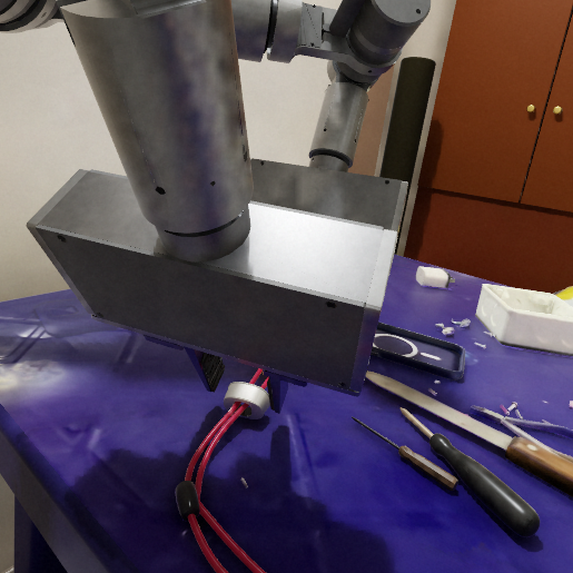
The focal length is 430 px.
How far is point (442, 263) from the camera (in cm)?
154.5
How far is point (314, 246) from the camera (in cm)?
18.2
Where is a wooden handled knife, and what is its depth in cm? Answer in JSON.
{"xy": [556, 474], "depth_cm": 29.7}
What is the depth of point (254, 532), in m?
0.236
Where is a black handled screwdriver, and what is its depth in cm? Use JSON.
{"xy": [485, 486], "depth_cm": 27.3}
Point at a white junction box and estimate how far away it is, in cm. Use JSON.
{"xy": [557, 323], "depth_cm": 52.0}
